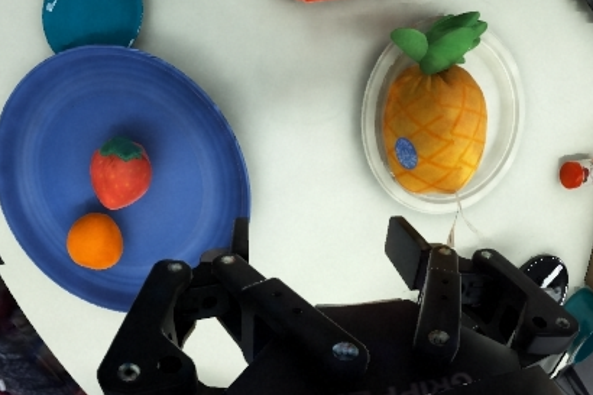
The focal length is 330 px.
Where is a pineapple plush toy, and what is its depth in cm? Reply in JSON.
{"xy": [421, 112], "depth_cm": 20.1}
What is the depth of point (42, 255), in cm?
29.2
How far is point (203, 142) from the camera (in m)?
0.274
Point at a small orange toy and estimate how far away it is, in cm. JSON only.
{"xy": [94, 239], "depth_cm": 25.8}
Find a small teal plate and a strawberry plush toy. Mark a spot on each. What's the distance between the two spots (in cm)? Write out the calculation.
Small teal plate: at (93, 3), depth ≈ 23.5 cm
Strawberry plush toy: at (113, 174), depth ≈ 22.9 cm
Offset in the image plane ≈ 14.6 cm
Depth offset = 23.5 - 22.9 = 0.6 cm
Straight-line distance = √(offset in the image plane² + depth offset²) = √(14.6² + 0.6²) = 14.6 cm
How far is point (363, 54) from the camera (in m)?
0.254
